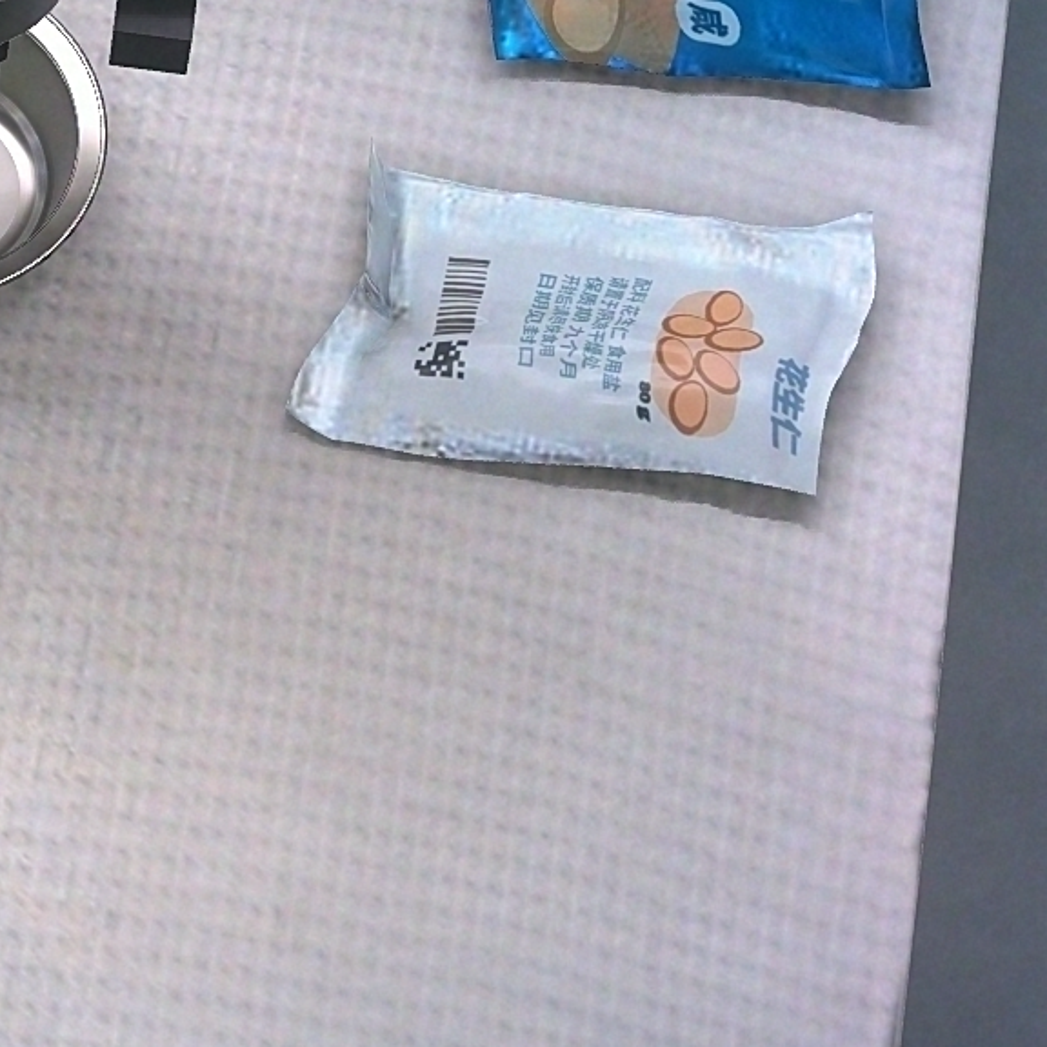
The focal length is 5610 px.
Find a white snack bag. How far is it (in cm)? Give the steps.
Position in the image: (458, 280)
Edges: (354, 289), (846, 363)
Apparent size = sqrt((846 - 354)^2 + (363 - 289)^2) = 498 px
Actual size: about 17.5 cm
Distance = focal length * actual size / apparent size = 5610 * 17.5 / 498 = 197.1 cm
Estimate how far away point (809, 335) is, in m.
1.961
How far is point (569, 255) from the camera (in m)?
1.978
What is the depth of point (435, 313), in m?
1.973
